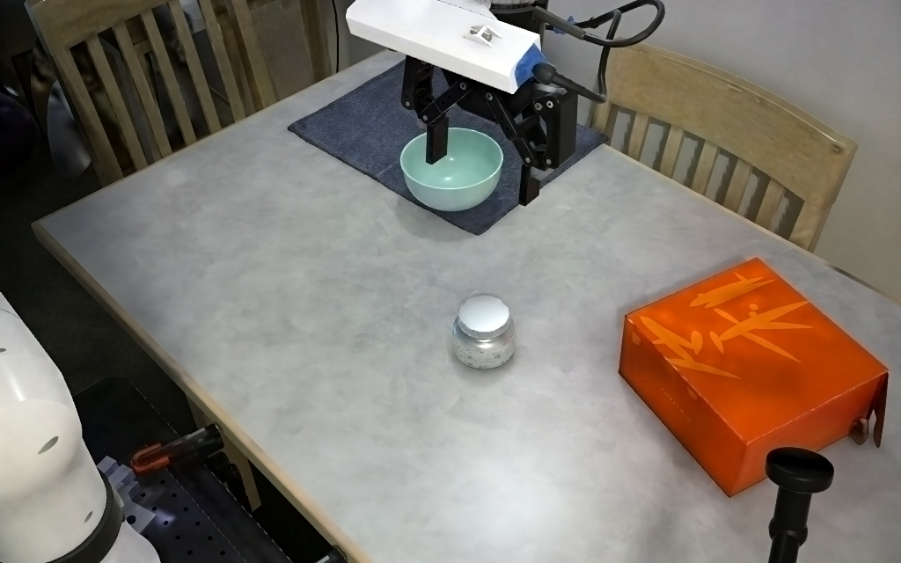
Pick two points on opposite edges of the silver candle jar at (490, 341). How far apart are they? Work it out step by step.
Physical size ~ 7.7 cm
Opposite edges: (453, 343), (515, 341)
Apparent size = sqrt((515 - 453)**2 + (343 - 341)**2) = 62 px
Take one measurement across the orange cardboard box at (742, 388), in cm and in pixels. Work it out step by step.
Physical size ~ 22.2 cm
Opposite edges: (681, 444), (825, 315)
Apparent size = sqrt((825 - 681)**2 + (444 - 315)**2) = 193 px
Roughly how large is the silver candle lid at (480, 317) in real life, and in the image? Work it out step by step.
Physical size ~ 6.2 cm
Opposite edges: (458, 317), (509, 317)
Apparent size = 509 - 458 = 51 px
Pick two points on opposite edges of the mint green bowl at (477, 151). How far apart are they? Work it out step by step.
Physical size ~ 14.8 cm
Opposite edges: (402, 169), (500, 169)
Apparent size = 500 - 402 = 98 px
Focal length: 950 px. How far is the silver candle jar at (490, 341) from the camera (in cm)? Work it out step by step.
Distance = focal length * physical size / apparent size = 950 * 7.7 / 62 = 118.0 cm
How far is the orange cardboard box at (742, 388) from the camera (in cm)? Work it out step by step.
Distance = focal length * physical size / apparent size = 950 * 22.2 / 193 = 109.3 cm
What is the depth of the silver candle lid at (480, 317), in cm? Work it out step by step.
Distance = focal length * physical size / apparent size = 950 * 6.2 / 51 = 115.5 cm
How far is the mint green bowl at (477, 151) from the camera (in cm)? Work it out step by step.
Distance = focal length * physical size / apparent size = 950 * 14.8 / 98 = 143.5 cm
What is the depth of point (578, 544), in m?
1.007
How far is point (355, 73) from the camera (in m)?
1.708
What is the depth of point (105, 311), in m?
2.367
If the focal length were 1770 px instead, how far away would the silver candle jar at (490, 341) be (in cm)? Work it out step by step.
Distance = focal length * physical size / apparent size = 1770 * 7.7 / 62 = 219.8 cm
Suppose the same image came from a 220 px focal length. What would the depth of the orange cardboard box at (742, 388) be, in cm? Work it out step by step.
Distance = focal length * physical size / apparent size = 220 * 22.2 / 193 = 25.3 cm
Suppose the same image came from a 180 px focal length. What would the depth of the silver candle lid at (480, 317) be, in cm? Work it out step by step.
Distance = focal length * physical size / apparent size = 180 * 6.2 / 51 = 21.9 cm
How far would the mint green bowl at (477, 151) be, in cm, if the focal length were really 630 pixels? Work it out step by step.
Distance = focal length * physical size / apparent size = 630 * 14.8 / 98 = 95.1 cm
